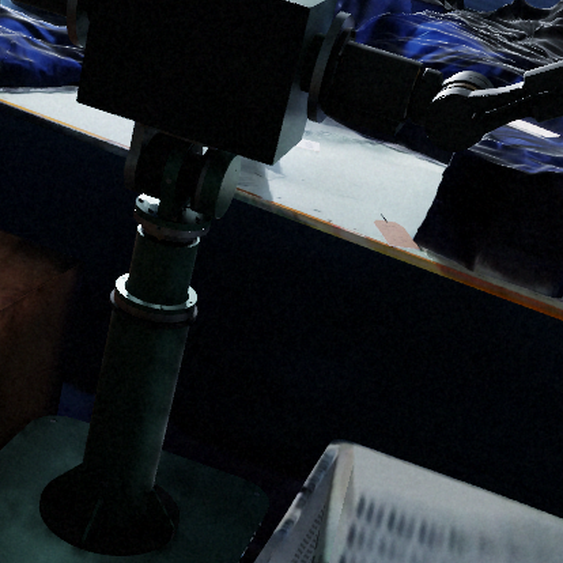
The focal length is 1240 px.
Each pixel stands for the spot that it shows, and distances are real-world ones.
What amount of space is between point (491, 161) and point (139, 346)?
0.695 metres

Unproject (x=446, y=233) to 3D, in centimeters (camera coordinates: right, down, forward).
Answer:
(29.4, -8.6, 220.3)

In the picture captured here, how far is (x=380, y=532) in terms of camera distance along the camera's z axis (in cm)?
240.0

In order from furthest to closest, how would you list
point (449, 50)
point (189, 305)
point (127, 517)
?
point (449, 50) > point (127, 517) > point (189, 305)

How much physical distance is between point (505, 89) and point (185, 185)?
0.527 m

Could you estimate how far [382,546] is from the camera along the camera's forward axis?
7.894ft

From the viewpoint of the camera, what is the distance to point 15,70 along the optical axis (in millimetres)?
2498

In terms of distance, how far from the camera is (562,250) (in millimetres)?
2133

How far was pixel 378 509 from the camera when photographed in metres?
2.388

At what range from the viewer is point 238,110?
6.002 ft

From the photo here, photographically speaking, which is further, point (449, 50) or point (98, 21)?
point (449, 50)

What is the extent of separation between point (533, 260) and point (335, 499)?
625mm

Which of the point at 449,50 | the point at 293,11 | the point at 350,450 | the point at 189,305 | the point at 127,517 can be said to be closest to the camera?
the point at 293,11

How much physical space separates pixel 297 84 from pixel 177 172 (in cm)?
23.8

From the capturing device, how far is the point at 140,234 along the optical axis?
199.9 centimetres

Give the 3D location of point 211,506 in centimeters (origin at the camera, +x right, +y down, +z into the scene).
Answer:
(-13.1, 42.2, 233.2)

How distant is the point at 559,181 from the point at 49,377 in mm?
1065

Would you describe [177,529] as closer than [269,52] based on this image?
No

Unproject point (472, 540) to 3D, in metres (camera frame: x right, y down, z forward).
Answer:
(0.363, 0.493, 2.343)

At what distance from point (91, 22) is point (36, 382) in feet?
2.768

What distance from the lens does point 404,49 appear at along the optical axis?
2919 mm

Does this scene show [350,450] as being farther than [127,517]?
Yes

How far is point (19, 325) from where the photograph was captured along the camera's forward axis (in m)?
2.276
